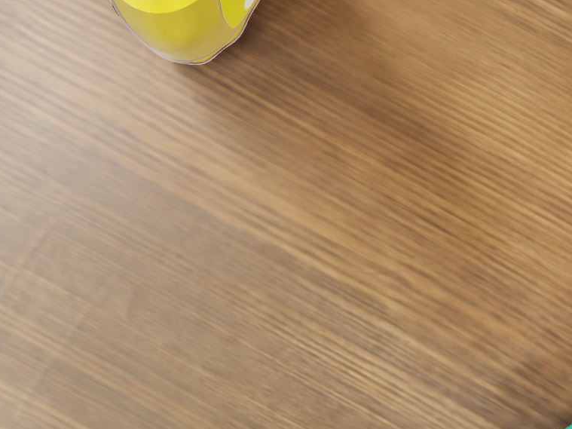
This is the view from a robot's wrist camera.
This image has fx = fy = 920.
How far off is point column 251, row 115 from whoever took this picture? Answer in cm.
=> 29.6 cm
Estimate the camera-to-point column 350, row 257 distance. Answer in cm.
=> 29.4 cm
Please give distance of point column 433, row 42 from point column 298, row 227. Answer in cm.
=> 7.3 cm
